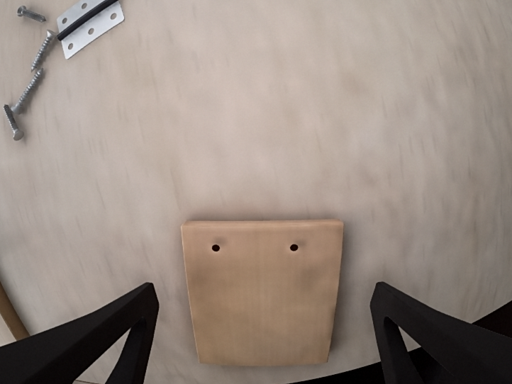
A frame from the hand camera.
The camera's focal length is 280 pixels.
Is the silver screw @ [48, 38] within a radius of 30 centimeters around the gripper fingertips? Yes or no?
Yes
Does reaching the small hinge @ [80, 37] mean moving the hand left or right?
Looks like left.
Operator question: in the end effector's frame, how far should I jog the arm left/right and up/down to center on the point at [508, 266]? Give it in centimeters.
You'd move 15.9 centimeters to the right and 1.3 centimeters down.
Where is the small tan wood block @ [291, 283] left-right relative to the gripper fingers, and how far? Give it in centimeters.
It comes to 1.1 centimeters to the right.
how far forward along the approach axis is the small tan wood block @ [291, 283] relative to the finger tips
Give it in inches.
About 0.4 inches along the axis.
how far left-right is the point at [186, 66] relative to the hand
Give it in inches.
1.3 inches to the left, approximately.
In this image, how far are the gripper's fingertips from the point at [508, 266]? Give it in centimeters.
About 16.0 centimeters straight-line.
